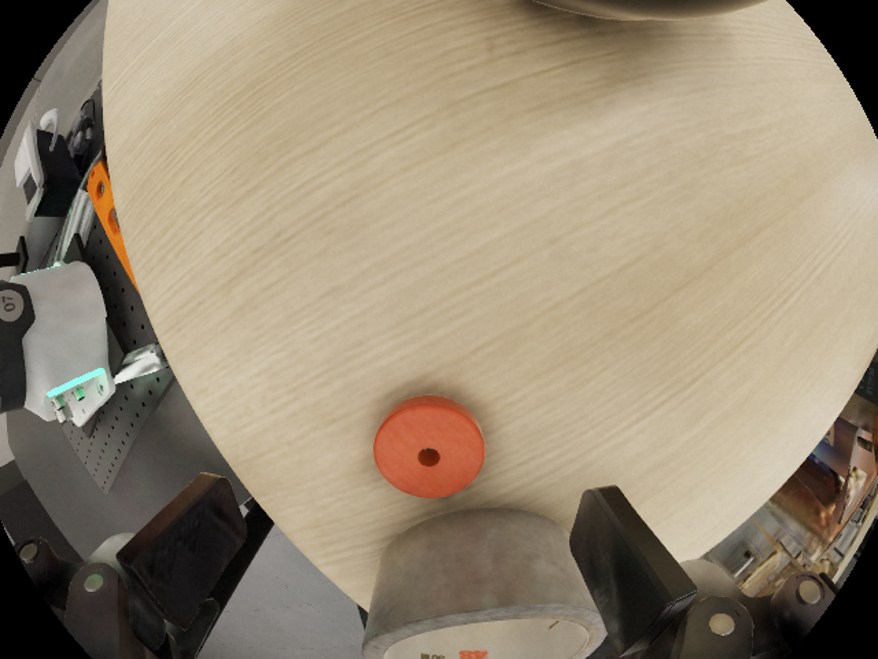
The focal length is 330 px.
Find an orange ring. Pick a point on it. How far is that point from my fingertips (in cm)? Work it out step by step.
Where the fingertips would meet: pixel (403, 489), depth ≈ 7.9 cm
Orange ring: pixel (421, 472), depth ≈ 10.2 cm
Forward = object depth - fingertip depth = 10.2 - 7.9 = 2.3 cm
Right of the fingertips ≈ 0.3 cm
Down from the fingertips ≈ 0.6 cm
Total distance = √(forward² + right² + down²) = √(2.3² + 0.3² + 0.6²) = 2.4 cm
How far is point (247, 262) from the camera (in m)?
0.100
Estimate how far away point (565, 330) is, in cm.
10.3
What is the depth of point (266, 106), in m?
0.089
